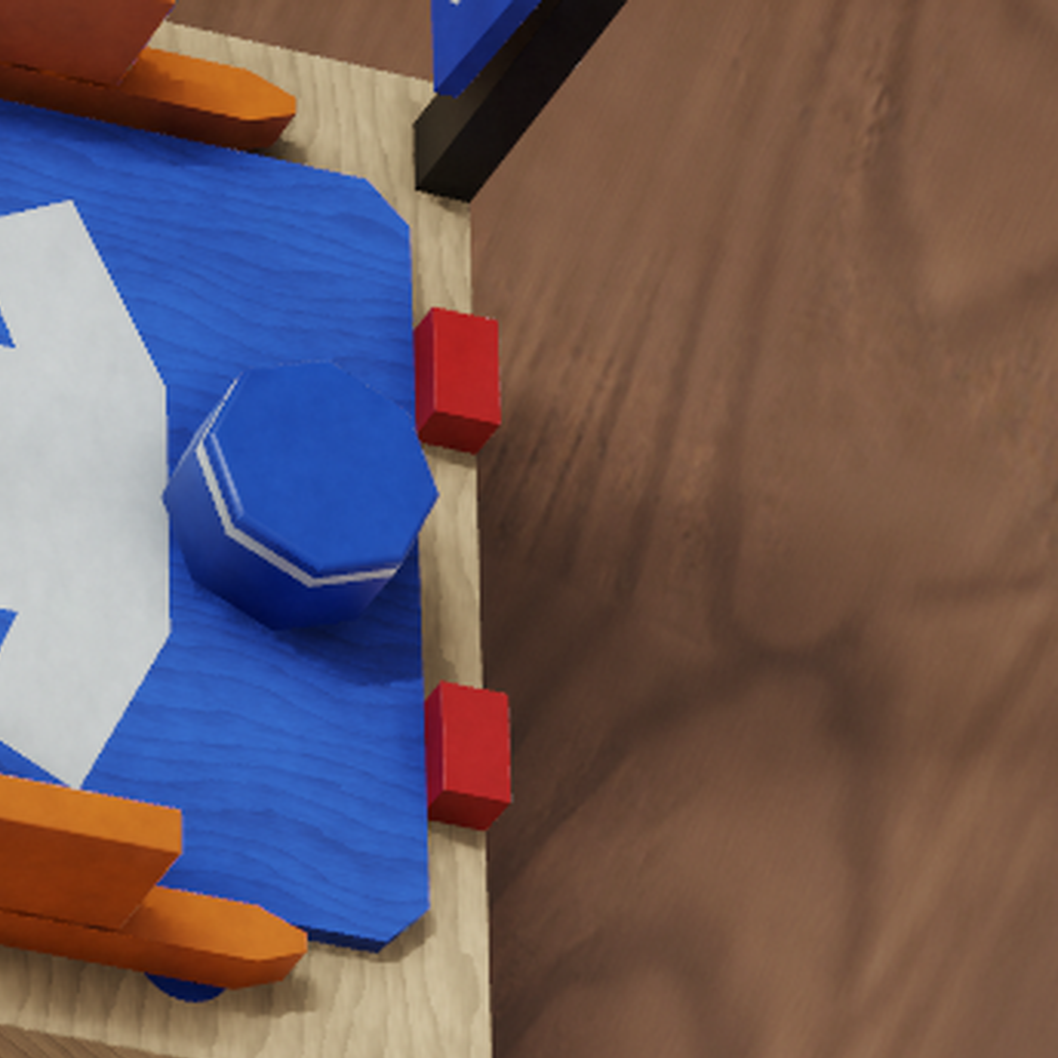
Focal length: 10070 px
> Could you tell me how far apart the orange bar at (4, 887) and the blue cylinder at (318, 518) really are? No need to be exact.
about 0.1 m
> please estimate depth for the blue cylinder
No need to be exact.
about 1.9 m
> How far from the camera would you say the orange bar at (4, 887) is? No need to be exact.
about 1.8 m
